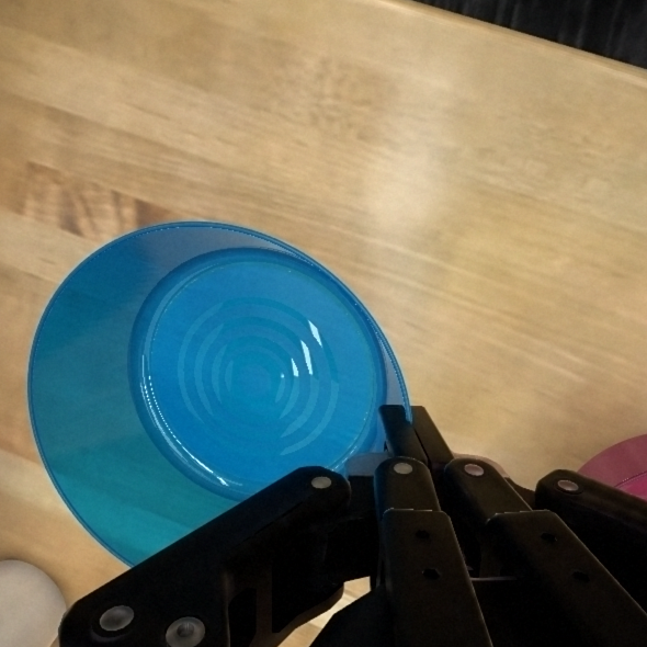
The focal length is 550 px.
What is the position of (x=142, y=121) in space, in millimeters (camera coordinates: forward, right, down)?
(242, -79, -88)

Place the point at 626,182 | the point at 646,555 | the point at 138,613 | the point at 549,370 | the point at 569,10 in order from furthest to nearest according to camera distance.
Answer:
the point at 569,10 → the point at 549,370 → the point at 626,182 → the point at 646,555 → the point at 138,613

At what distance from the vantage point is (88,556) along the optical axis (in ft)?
1.020

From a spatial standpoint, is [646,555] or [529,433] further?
[529,433]

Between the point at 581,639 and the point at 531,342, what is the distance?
17.1cm

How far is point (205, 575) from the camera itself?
83mm

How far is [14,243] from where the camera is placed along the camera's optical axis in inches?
10.68

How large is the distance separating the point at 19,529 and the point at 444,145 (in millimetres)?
308

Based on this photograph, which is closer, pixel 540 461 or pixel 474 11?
pixel 540 461

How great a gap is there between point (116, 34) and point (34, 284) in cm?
12.3

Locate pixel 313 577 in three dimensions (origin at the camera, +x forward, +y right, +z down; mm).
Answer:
(111, -2, 51)

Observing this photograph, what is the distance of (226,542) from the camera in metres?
0.091

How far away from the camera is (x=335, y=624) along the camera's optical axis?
3.20 inches

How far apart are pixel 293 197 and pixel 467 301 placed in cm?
8.6

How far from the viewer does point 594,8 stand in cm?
100.9

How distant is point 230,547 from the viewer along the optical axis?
0.293 feet

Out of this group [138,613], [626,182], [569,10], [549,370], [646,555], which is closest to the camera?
[138,613]

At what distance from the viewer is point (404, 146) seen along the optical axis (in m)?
0.221

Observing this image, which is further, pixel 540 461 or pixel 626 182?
pixel 540 461

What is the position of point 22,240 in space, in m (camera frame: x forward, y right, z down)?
(0.270, -0.146, -0.040)

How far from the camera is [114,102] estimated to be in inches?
9.57

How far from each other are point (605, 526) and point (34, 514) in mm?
308

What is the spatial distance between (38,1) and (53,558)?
0.286m
